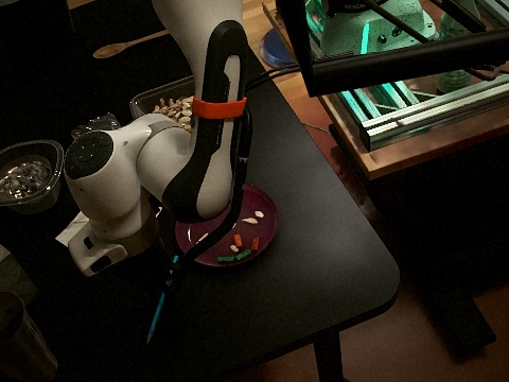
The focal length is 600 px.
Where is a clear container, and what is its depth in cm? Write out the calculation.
Location: (1, 159)
Opposite edges: (17, 212), (24, 142)
Apparent span = √((24 − 17)² + (212 − 142)²) = 70 px
Physical span ≈ 14.9 cm
Distance = focal length × physical span ÷ apparent span = 600 × 14.9 ÷ 70 = 127.7 cm
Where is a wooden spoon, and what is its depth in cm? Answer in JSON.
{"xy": [113, 51], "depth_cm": 152.5}
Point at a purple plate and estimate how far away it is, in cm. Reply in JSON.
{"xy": [253, 198], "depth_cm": 111.9}
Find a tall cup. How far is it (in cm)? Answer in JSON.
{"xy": [23, 360], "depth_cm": 88.0}
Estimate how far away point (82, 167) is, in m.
0.73
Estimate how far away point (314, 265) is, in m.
1.01
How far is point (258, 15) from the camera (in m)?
2.73
